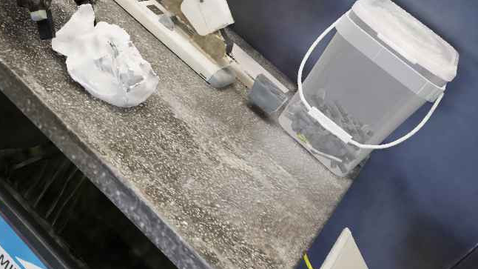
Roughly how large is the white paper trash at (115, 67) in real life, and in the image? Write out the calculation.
True size ≈ 14.9 cm
Edges: (64, 25), (149, 96)
Size in pixels = √((149 - 64)² + (96 - 25)²) = 111 px
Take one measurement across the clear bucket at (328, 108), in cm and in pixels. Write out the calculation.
True size ≈ 22.5 cm
Edges: (314, 155), (394, 49)
Size in pixels = √((394 - 314)² + (155 - 49)²) = 133 px
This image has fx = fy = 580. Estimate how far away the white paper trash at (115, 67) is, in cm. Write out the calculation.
Distance from the camera = focal length × true size / size in pixels = 580 × 14.9 / 111 = 77.9 cm
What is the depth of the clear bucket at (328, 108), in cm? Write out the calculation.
Distance from the camera = focal length × true size / size in pixels = 580 × 22.5 / 133 = 98.1 cm
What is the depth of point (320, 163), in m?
0.994
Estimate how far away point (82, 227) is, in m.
1.265
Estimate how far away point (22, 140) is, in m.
0.987
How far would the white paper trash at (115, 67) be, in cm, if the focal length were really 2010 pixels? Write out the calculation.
Distance from the camera = focal length × true size / size in pixels = 2010 × 14.9 / 111 = 269.8 cm
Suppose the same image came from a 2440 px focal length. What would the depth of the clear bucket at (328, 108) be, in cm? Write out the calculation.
Distance from the camera = focal length × true size / size in pixels = 2440 × 22.5 / 133 = 412.8 cm
